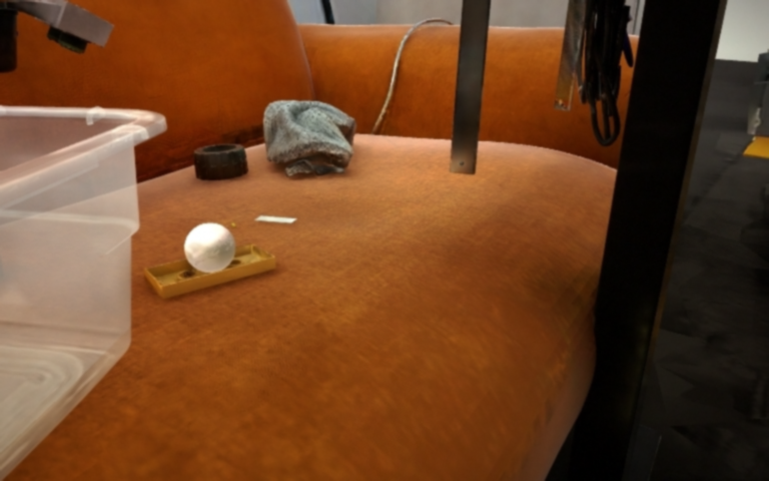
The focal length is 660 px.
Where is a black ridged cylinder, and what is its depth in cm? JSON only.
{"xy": [227, 164], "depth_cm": 76.2}
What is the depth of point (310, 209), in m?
0.654
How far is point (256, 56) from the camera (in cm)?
95.3
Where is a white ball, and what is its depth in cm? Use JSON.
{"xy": [212, 248], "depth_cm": 47.6}
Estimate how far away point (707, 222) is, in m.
1.959
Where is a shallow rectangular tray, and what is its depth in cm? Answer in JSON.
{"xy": [248, 258], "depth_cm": 52.6}
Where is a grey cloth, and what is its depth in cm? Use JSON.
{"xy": [318, 142], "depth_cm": 75.5}
